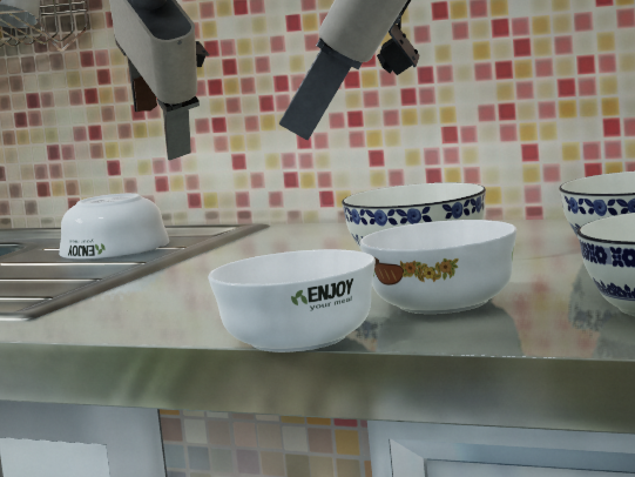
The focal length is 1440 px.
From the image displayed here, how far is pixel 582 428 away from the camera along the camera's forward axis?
1100mm

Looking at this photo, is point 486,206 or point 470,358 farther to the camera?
point 486,206

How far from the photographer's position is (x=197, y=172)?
1917 millimetres

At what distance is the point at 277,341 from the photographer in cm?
117.5

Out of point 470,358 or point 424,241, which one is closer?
point 470,358

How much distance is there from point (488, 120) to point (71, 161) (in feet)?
2.040

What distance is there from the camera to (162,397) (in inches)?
50.11

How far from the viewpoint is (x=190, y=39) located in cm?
144.7

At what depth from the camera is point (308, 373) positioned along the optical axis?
1200 mm

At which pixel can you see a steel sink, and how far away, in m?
(31, 276), 1.710 m

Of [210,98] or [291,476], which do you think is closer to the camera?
[291,476]

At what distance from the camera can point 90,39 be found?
6.405ft

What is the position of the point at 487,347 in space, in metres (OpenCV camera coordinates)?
(0.135, 0.086, 1.149)

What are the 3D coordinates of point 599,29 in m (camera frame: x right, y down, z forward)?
(0.320, -0.237, 1.639)

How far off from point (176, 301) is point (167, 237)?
15.96 inches

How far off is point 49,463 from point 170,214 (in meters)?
0.635

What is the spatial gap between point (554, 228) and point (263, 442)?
0.535 meters

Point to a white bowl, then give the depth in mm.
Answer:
(466,255), 1240 mm

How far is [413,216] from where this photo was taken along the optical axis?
4.772 feet
